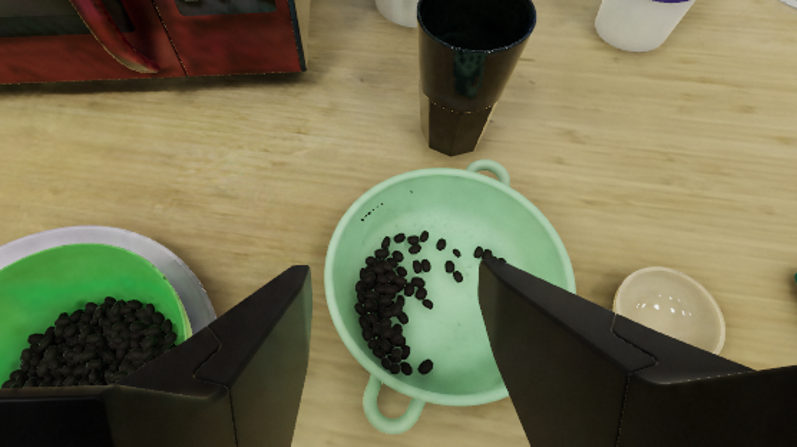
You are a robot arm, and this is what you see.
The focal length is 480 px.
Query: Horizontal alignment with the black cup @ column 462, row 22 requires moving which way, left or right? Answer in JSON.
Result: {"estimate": "right"}
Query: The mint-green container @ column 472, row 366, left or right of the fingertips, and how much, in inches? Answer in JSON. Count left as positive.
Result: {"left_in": -2.7}
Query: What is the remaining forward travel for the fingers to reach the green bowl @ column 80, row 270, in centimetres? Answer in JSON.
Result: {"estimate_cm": 19.3}
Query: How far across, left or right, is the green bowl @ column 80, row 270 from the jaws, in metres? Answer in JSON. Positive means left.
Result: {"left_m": 0.192}
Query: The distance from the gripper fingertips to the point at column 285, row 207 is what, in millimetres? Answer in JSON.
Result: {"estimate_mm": 292}
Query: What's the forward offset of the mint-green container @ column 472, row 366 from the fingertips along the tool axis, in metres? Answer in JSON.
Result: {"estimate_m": 0.171}
